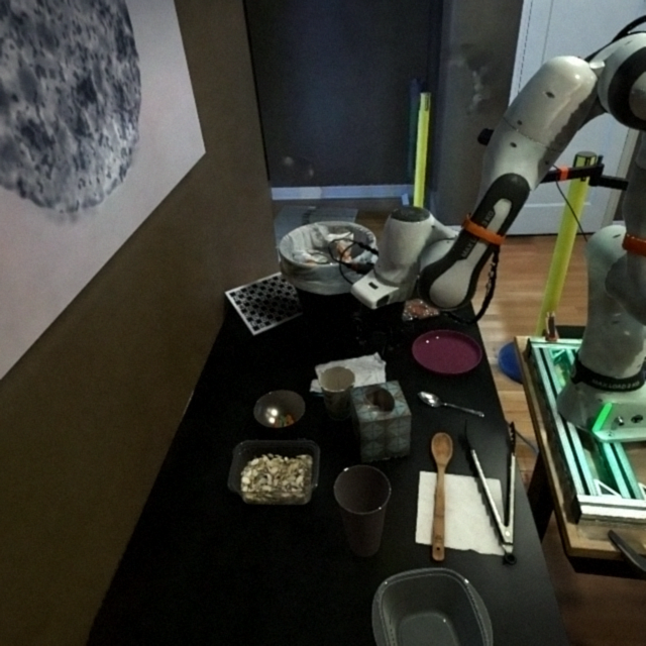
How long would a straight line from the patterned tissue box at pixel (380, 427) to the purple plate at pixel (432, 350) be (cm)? 42.8 cm
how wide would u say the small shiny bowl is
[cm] 12.2 cm
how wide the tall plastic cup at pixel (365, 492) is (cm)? 7.7 cm
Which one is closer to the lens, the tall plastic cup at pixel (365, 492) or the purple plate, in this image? the tall plastic cup
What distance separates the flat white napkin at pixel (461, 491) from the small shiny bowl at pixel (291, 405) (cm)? 44.8 cm
